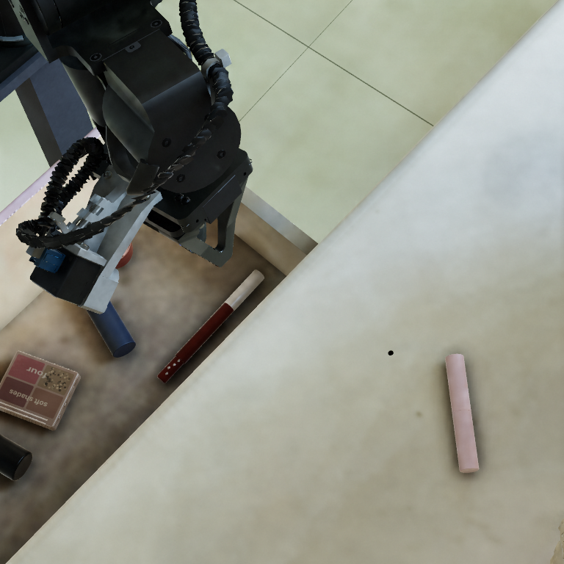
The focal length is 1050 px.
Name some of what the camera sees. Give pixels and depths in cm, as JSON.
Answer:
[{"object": "eyeshadow palette", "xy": [42, 384], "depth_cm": 89.2}, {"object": "pink cosmetic tube", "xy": [466, 432], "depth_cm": 73.1}, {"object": "dark red cosmetic pen", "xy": [167, 372], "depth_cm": 89.4}]

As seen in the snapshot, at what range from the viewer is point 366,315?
0.783 meters

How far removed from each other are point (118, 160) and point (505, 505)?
352 millimetres

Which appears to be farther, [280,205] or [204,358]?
[280,205]

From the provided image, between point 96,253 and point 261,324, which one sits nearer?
point 96,253

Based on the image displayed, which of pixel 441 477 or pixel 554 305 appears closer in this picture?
pixel 441 477

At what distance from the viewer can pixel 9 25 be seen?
846mm

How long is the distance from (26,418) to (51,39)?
39.7 centimetres

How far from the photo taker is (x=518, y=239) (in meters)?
0.804

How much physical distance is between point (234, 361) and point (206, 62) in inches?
11.01

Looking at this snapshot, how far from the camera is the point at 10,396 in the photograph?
0.889m

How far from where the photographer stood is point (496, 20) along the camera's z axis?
70.14 inches

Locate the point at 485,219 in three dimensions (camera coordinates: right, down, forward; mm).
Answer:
(157, -48, 812)

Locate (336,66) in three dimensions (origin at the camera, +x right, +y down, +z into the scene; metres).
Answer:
(0.091, -0.359, 1.753)

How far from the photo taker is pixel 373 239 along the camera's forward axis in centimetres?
80.7

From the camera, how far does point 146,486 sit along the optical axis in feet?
2.414

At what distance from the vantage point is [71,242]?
58.3cm

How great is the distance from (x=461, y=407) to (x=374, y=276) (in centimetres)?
12.2
